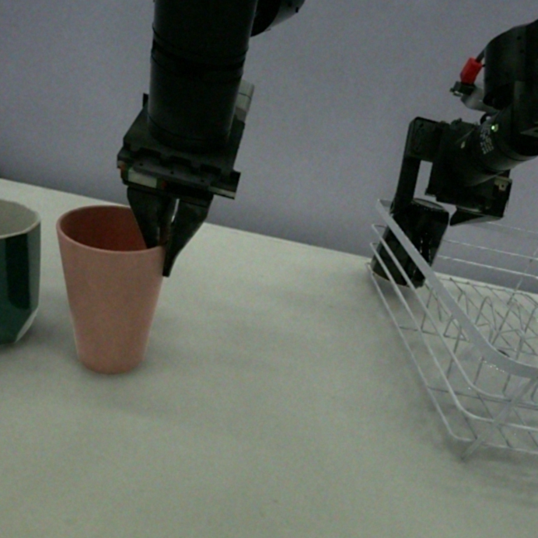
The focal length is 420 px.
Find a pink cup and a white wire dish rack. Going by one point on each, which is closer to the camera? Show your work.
Pink cup: at (120, 301), depth ≈ 31.8 cm
White wire dish rack: at (435, 284), depth ≈ 40.2 cm
Depths: 31.8 < 40.2
Answer: pink cup
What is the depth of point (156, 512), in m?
0.272
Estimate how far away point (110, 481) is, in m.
0.284
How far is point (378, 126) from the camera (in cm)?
67.7
